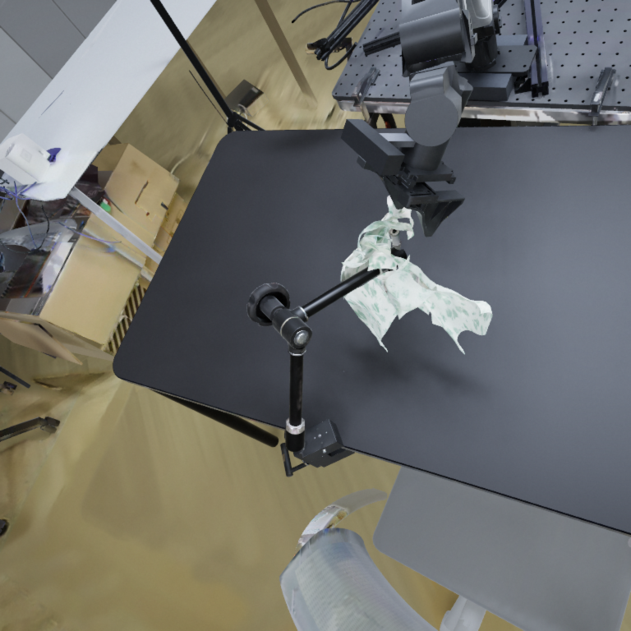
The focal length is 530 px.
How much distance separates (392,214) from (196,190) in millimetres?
692

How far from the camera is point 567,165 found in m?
0.97

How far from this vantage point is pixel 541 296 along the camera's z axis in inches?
34.73

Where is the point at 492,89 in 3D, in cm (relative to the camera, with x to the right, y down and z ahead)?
(35.0, -44.6, 105.2)

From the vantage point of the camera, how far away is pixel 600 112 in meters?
0.98

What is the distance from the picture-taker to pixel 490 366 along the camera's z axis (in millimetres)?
865

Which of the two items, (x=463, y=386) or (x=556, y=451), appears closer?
(x=556, y=451)

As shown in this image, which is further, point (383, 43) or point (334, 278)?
point (383, 43)

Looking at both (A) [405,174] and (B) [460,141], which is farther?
(B) [460,141]

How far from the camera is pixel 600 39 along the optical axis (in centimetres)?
104.1

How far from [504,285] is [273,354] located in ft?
1.46

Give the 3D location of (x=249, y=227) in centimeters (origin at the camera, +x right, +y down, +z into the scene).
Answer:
(-15.1, -19.9, 121.0)

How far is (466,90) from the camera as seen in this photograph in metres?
0.61

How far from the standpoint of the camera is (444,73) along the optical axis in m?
0.56

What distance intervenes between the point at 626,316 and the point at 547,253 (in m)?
0.16

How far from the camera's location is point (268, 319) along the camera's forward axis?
2.757 ft

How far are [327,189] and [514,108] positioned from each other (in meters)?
0.41
